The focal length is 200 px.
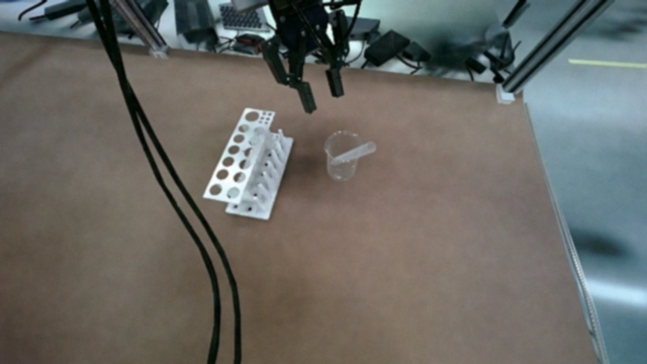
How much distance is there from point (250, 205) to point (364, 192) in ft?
0.874

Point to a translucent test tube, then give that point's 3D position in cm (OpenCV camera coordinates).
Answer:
(369,147), at (8.1, -6.1, 35.1)

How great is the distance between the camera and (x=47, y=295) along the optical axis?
1.275 ft

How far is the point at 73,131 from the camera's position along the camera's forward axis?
563 mm

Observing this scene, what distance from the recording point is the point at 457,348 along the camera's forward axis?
34.5cm

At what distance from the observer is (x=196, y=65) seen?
26.71 inches

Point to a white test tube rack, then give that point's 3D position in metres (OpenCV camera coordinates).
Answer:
(270, 187), at (-0.124, 0.013, 0.466)

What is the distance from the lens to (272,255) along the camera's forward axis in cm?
41.5

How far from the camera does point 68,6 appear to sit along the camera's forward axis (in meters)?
0.818

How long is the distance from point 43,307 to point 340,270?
0.567 m

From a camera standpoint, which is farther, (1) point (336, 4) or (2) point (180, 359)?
(2) point (180, 359)

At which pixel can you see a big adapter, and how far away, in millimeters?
(380,49), 659 millimeters

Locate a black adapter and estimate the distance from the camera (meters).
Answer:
(411, 54), 0.653 meters

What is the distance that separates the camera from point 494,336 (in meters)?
0.352

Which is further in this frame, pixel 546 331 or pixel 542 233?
pixel 542 233

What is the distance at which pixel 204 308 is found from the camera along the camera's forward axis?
37.6 centimetres

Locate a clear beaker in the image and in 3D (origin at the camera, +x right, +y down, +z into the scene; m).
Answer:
(334,142), at (0.023, -0.088, 0.441)

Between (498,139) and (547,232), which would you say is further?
(498,139)

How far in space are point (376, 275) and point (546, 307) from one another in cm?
31.0

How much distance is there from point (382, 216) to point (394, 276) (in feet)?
0.395

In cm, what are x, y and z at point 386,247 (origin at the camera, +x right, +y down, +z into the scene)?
(13.2, 13.6, 41.8)

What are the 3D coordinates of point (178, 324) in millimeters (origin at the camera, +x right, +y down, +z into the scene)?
(-265, 259, 366)
